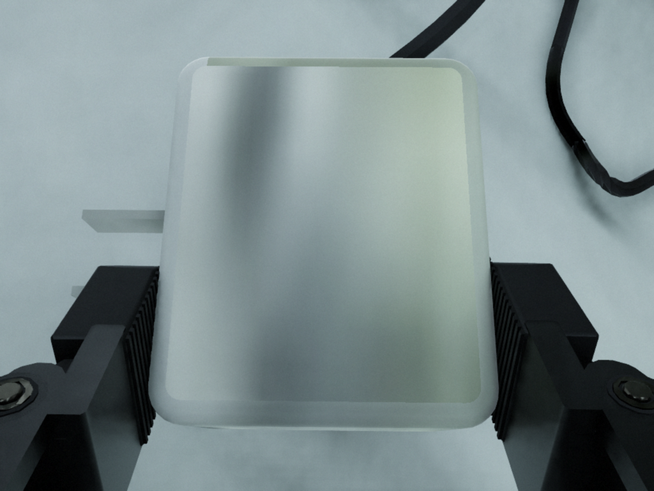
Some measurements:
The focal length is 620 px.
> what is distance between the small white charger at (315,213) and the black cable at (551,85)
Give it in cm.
13.7 centimeters
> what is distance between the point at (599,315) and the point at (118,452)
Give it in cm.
14.2 centimeters
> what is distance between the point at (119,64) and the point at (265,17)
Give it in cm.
5.0 centimeters
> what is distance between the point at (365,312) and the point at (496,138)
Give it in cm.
12.7 centimeters
